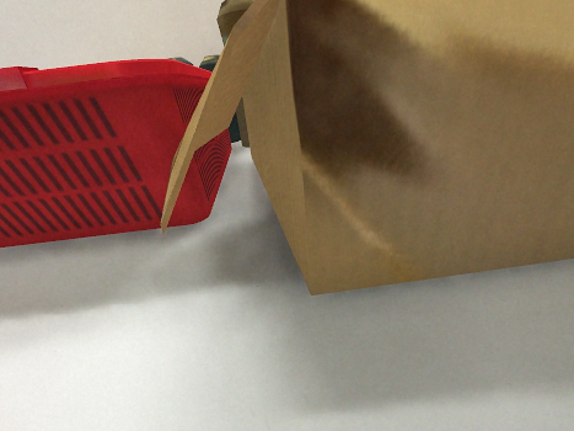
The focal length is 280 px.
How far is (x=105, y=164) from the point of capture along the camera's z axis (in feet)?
0.46

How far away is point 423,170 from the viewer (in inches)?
3.49

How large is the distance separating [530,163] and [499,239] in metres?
0.03

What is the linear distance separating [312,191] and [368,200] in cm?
1.9

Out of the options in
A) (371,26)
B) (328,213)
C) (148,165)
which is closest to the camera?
(371,26)

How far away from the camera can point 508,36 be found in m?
0.07

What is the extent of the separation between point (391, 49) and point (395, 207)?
4.6cm

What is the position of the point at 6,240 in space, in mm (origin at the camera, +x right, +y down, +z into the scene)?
(-173, 15, 162)

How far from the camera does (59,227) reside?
160 mm

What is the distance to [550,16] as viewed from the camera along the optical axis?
2.93 inches

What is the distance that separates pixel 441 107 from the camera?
0.266ft

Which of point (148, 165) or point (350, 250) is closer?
point (350, 250)

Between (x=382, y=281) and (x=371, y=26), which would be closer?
(x=371, y=26)

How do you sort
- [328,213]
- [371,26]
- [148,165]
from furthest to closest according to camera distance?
[148,165]
[328,213]
[371,26]

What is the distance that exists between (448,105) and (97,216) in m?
0.18

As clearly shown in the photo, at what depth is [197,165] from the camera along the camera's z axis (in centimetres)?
17.2

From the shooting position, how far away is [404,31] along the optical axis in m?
0.07

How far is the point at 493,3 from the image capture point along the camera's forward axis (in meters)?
0.07

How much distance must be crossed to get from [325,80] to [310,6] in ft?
0.06

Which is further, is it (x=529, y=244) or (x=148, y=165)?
(x=148, y=165)

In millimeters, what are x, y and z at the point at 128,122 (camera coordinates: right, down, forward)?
(-78, -45, 131)

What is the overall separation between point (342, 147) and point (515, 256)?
8.2 centimetres

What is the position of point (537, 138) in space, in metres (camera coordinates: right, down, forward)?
(0.077, -0.024, 0.089)
